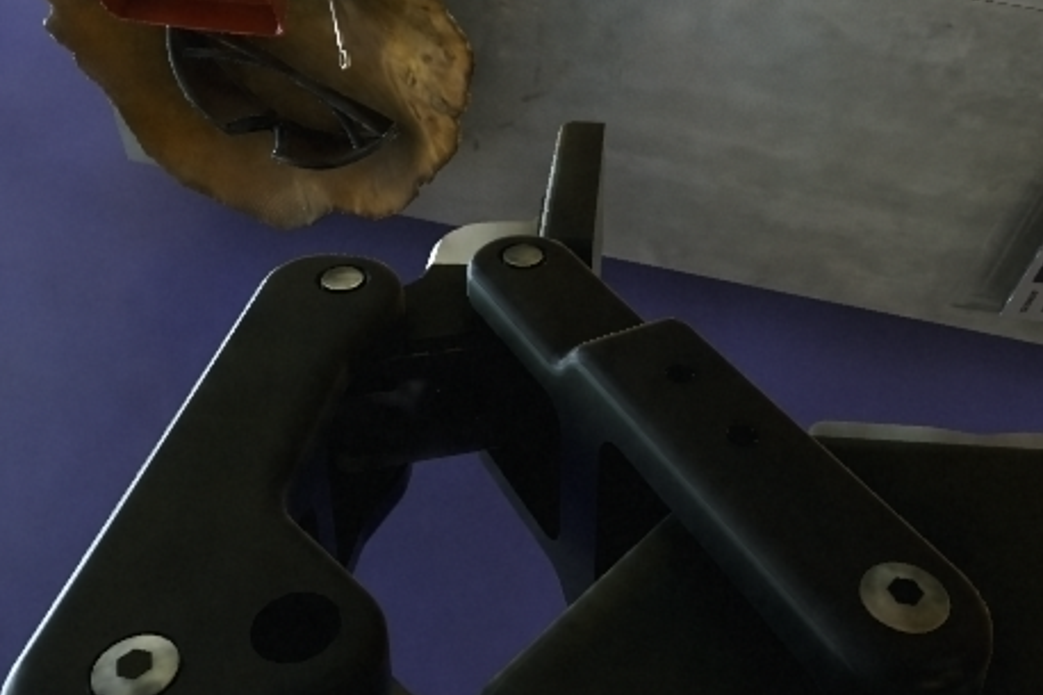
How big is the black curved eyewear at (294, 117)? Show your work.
Real size ≈ 12.2 cm
Edges: (168, 48), (367, 157)
Apparent size = √((367 − 168)² + (157 − 48)²) = 227 px
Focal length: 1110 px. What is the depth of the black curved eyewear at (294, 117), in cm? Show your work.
Distance from the camera = focal length × real size / apparent size = 1110 × 12.2 / 227 = 59.7 cm
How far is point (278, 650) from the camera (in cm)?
7.8
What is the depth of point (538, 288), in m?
0.112
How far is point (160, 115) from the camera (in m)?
0.632
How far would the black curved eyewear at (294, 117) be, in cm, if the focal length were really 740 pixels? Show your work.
Distance from the camera = focal length × real size / apparent size = 740 × 12.2 / 227 = 39.8 cm
